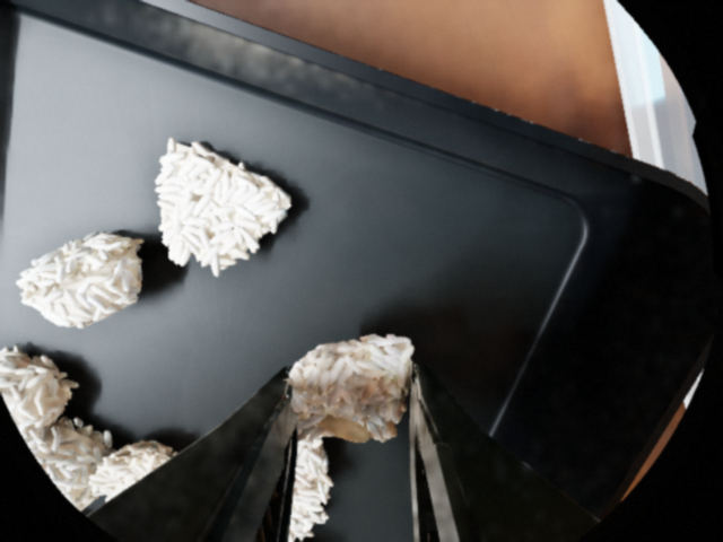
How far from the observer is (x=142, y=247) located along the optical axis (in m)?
0.12

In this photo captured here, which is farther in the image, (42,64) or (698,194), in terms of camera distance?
(42,64)

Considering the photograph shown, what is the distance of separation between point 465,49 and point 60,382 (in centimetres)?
14.1

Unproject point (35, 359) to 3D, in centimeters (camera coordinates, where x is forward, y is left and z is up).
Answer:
(13.0, 9.3, -2.5)

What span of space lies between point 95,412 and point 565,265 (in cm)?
14.5

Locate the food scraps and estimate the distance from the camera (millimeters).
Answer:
(368, 390), 96 millimeters

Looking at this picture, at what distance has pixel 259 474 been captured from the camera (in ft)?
0.21

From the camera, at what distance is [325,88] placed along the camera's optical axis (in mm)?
86

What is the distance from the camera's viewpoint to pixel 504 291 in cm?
12.6

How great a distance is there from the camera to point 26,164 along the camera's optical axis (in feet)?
0.38

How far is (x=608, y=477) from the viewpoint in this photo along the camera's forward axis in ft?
0.32

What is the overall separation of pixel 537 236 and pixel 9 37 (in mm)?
138

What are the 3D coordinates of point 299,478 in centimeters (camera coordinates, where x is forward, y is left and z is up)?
(13.2, 1.8, -6.0)

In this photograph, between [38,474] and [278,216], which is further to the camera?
[278,216]

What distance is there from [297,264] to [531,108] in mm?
72

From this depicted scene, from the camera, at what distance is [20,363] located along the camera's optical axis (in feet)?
0.41

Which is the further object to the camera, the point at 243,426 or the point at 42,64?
the point at 42,64

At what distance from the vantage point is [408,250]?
12.3 cm
